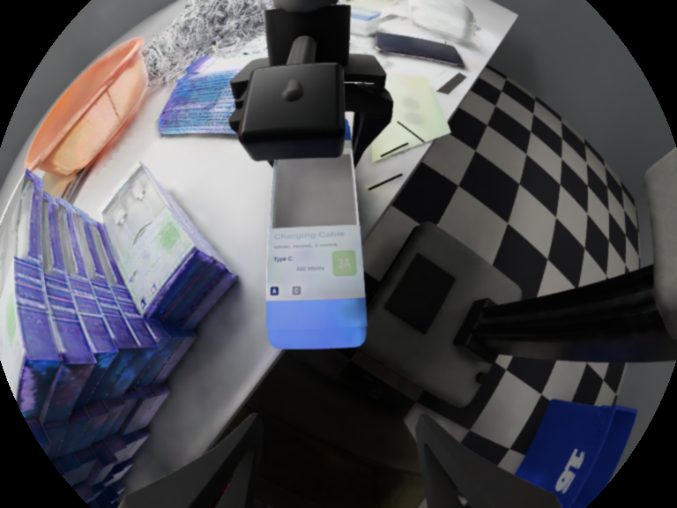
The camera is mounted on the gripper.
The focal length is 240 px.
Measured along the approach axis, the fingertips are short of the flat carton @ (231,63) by 26.8 centimeters.
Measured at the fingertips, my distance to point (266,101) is 14.4 centimeters.
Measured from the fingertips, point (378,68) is 21.1 centimeters away.
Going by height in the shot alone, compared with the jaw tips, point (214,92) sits higher.
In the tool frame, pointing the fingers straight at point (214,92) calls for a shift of 17.1 centimeters to the left and 25.1 centimeters up.
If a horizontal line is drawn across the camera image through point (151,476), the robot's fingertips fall above it.
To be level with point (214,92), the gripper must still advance 23.2 centimeters.
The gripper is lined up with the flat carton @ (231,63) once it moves 16.6 centimeters to the left and 31.5 centimeters up.
